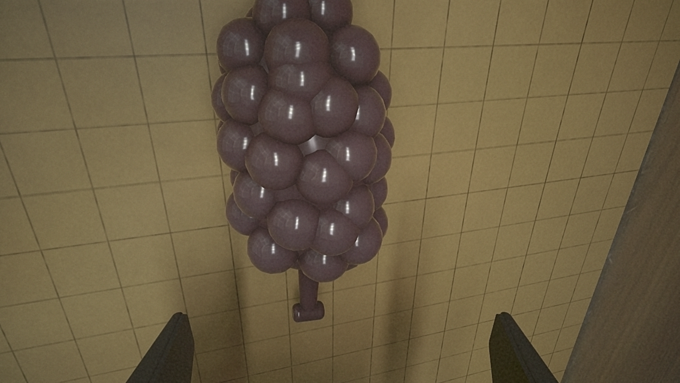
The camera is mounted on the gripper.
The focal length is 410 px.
Q: What is the depth value of point (302,350)?
A. 7.4 cm
B. 4.1 cm
C. 13.3 cm
D. 24.0 cm
A: D.
Q: Quick check: how far is point (158,211) from point (224,222)?
A. 1.7 cm
B. 2.9 cm
C. 4.8 cm
A: B.
Q: Quick check: how far is point (311,336) from point (440,76)?
A. 15.9 cm
B. 25.6 cm
A: A.
